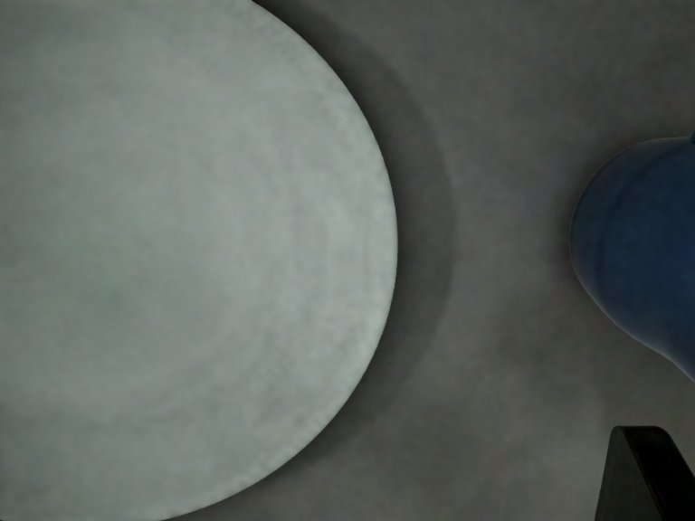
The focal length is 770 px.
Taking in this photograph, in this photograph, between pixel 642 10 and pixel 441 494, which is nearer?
pixel 642 10

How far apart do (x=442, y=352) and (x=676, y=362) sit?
67mm

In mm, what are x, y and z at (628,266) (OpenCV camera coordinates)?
(70, 1, 190)

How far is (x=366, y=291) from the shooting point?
0.199m

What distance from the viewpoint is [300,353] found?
20.4cm

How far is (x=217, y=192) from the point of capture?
189mm

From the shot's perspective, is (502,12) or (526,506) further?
(526,506)

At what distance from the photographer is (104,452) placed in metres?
0.200

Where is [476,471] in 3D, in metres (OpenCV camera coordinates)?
(0.041, 0.067, 0.245)

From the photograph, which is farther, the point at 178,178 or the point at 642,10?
the point at 642,10

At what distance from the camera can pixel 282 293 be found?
20.0cm

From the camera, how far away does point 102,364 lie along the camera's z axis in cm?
19.6

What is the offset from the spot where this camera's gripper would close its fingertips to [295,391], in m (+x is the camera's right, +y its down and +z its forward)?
(-0.006, 0.011, 0.085)

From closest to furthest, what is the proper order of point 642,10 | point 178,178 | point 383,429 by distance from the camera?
point 178,178, point 642,10, point 383,429

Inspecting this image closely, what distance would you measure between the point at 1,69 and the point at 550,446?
0.193 meters

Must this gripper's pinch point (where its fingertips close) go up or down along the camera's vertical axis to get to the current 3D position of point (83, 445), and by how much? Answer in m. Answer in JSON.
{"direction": "down", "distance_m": 0.024}

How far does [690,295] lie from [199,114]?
0.118 m

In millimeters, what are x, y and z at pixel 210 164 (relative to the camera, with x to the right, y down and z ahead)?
(-33, -23, 186)

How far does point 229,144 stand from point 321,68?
0.029m

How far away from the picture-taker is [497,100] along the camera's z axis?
0.680 ft

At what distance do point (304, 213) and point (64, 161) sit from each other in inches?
2.28

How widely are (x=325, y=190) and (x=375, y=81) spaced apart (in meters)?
0.032

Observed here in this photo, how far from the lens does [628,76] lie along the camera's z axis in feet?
0.705

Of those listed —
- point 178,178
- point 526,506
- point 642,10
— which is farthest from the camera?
point 526,506

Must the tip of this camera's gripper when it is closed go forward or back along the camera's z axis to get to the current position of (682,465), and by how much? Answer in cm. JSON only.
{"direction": "back", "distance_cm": 2.5}

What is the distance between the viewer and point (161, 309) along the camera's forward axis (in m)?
0.195

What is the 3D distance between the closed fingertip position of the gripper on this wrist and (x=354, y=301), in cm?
8.2
